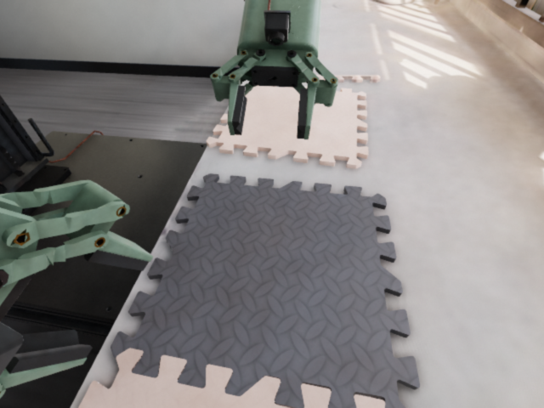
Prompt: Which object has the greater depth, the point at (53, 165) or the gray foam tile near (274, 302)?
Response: The point at (53, 165).

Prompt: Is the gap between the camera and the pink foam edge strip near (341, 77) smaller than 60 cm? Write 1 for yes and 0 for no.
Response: 0

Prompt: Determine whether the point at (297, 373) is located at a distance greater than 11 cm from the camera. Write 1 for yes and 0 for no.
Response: 1

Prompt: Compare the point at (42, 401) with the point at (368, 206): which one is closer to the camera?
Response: The point at (368, 206).

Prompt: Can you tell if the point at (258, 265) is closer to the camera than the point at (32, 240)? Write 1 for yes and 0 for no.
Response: 0

